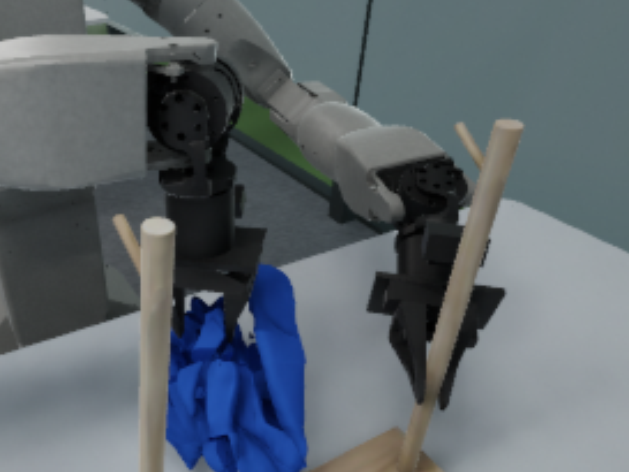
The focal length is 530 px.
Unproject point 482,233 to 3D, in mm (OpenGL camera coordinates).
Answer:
(102, 3, -403)

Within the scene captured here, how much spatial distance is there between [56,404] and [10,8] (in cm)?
48.6

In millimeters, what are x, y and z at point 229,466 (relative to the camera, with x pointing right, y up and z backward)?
(-74, -190, -445)

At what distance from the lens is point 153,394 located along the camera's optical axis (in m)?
0.270

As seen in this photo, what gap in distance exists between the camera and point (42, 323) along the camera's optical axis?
0.879 metres

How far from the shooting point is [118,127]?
0.332 meters

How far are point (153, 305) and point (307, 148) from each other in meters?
0.602

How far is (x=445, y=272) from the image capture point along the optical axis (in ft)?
1.754

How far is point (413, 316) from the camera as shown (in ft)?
1.638

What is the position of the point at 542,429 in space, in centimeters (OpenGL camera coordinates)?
(22.2, -20.3, -67.2)

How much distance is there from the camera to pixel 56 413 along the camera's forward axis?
1.848 ft

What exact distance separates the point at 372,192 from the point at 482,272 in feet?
1.121

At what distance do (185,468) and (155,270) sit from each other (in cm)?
39.2

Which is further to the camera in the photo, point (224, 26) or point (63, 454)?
point (224, 26)

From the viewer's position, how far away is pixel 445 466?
1.999 ft

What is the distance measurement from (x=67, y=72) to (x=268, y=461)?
1.127 ft

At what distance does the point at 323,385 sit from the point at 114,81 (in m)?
0.466

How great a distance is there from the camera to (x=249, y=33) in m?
0.866

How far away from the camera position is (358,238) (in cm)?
231.6
